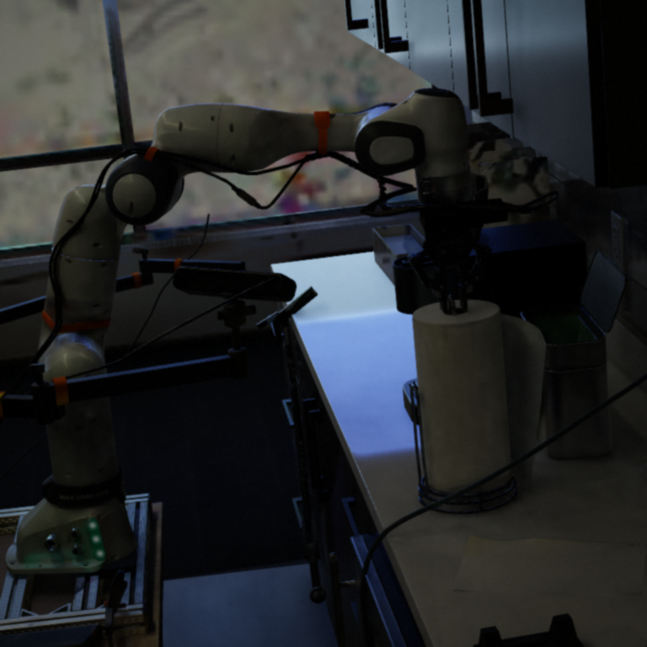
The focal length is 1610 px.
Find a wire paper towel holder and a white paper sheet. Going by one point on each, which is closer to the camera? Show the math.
Wire paper towel holder: at (423, 480), depth ≈ 272.3 cm
White paper sheet: at (628, 569), depth ≈ 238.9 cm
Compare the depths: 238.9 < 272.3
Closer: white paper sheet
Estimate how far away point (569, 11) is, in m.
2.098
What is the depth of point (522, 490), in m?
2.720
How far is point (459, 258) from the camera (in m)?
2.587
